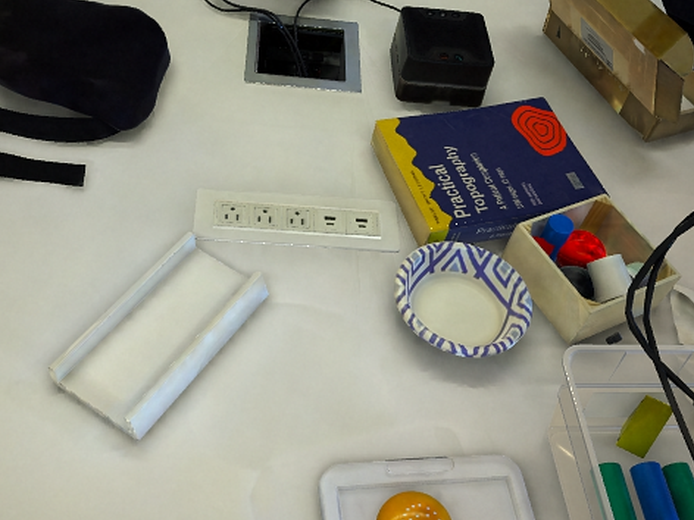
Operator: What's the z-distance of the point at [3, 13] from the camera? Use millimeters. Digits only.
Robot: 1017
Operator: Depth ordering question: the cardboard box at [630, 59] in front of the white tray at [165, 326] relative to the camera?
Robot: No.
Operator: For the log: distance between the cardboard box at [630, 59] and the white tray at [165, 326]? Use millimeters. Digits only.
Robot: 688
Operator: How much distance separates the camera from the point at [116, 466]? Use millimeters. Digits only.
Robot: 732
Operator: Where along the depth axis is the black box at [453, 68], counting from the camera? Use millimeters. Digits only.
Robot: 1078
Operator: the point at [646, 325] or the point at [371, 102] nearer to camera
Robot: point at [646, 325]
